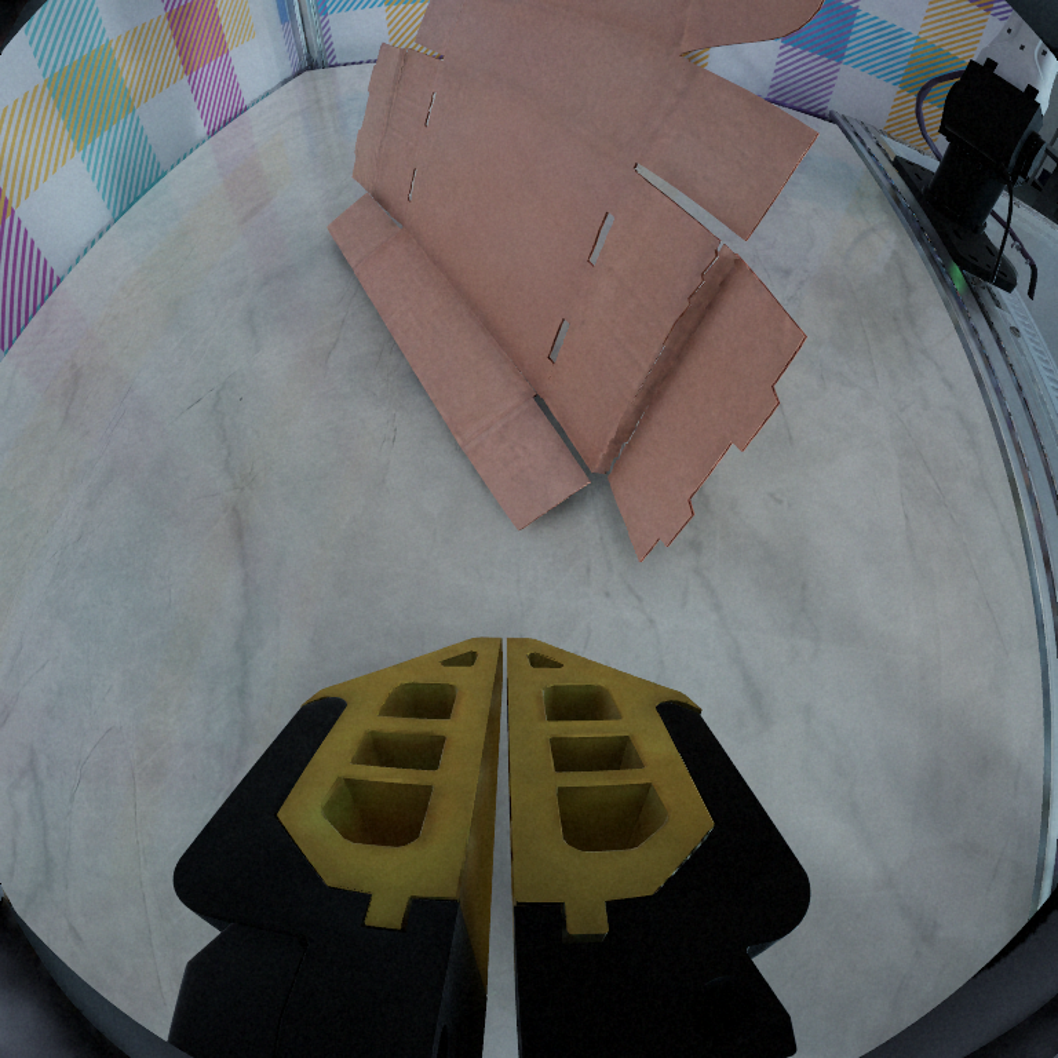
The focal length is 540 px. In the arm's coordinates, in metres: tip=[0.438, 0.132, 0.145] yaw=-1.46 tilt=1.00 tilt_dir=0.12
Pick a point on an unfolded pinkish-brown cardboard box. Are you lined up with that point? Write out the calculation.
Unfolded pinkish-brown cardboard box: at (488, 148)
Going straight down, the gripper lands at: (510, 708)
Offset right in the picture ≈ -0.015 m
Offset up in the picture ≈ 0.200 m
Picture right, in the arm's axes = (cos(yaw), sin(yaw)) = (cos(-1.46), sin(-1.46)) = (0.111, -0.994)
Picture up, in the arm's axes = (-sin(yaw), cos(yaw)) = (0.994, 0.111)
Move = offset right · picture right + offset up · picture up = -0.015 · (0.111, -0.994) + 0.200 · (0.994, 0.111) = (0.197, 0.037) m
New position = tip + move = (0.438, 0.132) + (0.197, 0.037) = (0.635, 0.169) m
Distance to move = √(0.197² + 0.037²) = 0.200 m
Lined up (within 0.02 m)? 0.200 ≥ 0.02, so no
